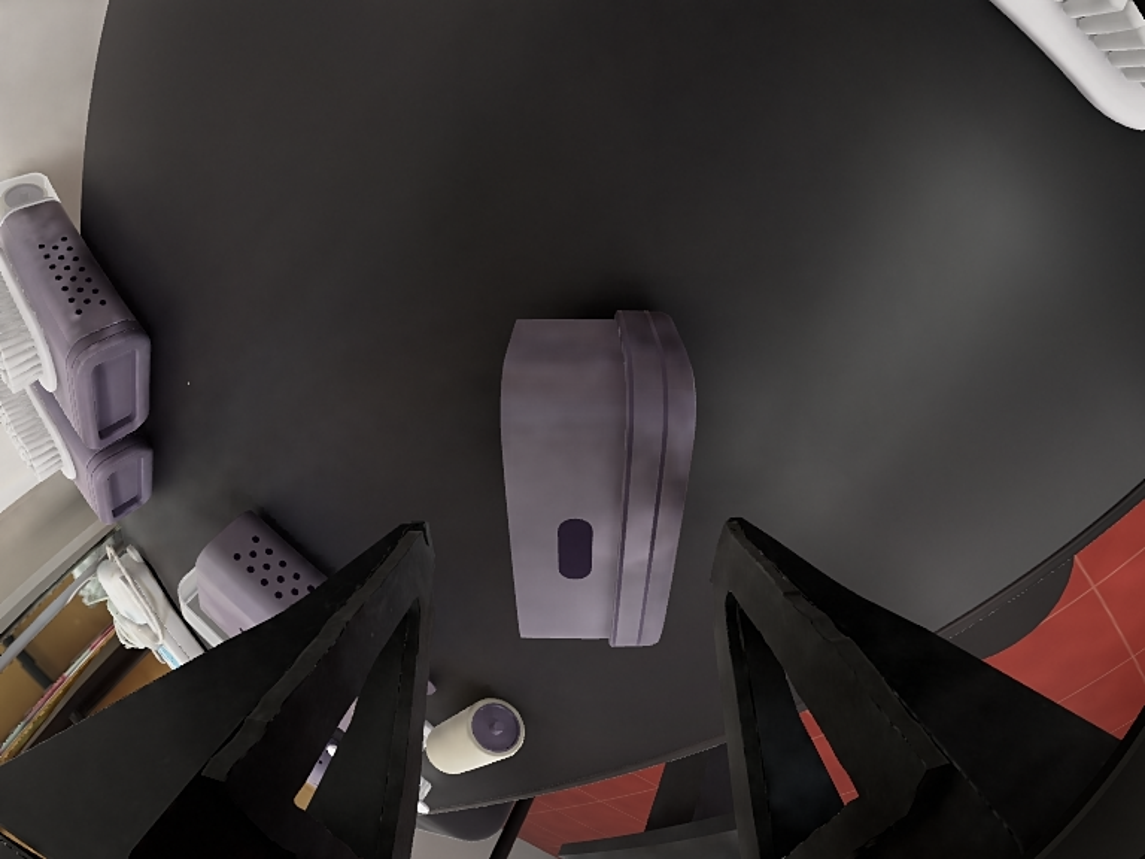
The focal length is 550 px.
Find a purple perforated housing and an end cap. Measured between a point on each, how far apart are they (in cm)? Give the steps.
Purple perforated housing: pixel (55, 245), depth ≈ 17.1 cm
End cap: pixel (598, 469), depth ≈ 9.2 cm
Offset in the image plane ≈ 27.4 cm
Depth offset = 17.1 - 9.2 = 7.9 cm
Straight-line distance = √(offset in the image plane² + depth offset²) = √(27.4² + 7.9²) = 28.5 cm
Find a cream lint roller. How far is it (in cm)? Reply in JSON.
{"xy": [482, 724], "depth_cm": 22.2}
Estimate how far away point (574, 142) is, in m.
0.107
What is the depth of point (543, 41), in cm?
9.7
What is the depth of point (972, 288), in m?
0.091
